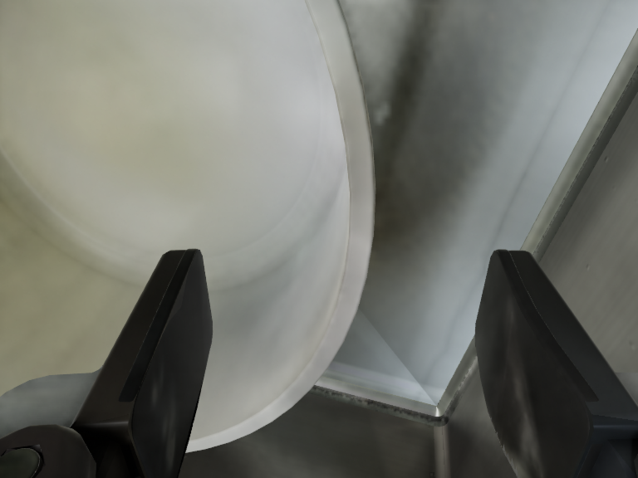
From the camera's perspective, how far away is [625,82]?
173 millimetres

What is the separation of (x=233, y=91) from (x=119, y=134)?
69mm

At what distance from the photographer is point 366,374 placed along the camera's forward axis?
294 mm

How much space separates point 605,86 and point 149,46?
0.652 feet

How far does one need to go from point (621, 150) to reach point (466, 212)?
7.0 centimetres

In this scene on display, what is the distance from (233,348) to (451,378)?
0.500 ft

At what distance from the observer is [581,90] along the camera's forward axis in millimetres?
182

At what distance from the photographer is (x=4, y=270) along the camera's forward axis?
23.5 cm

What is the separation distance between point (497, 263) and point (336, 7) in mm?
57

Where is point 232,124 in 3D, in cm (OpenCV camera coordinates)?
(-4.2, -5.6, 21.4)

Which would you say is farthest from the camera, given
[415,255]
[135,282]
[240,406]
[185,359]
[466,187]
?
[135,282]

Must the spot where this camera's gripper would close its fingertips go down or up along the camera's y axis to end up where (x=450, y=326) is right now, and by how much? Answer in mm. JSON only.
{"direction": "down", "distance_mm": 43}

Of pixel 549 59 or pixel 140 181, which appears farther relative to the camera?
pixel 140 181

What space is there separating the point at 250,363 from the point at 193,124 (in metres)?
0.12

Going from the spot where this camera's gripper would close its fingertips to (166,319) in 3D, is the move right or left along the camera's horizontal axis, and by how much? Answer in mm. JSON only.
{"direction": "left", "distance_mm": 26}

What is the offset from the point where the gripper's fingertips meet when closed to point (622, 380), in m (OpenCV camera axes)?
(0.034, 0.009, -0.032)

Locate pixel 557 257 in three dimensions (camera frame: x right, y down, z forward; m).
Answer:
(0.107, 0.008, 0.198)

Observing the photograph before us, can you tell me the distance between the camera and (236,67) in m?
0.20

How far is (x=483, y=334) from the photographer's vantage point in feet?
0.27

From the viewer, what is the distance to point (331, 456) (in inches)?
10.34

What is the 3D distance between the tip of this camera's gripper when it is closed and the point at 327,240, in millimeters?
94

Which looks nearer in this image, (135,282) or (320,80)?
(320,80)

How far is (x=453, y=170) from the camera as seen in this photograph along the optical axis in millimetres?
211

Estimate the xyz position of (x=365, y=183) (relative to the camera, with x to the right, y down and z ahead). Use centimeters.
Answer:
(1.1, -1.3, 10.1)

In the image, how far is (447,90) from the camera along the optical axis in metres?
0.19

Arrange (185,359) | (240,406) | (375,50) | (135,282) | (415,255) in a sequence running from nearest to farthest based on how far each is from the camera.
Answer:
(185,359)
(240,406)
(375,50)
(415,255)
(135,282)
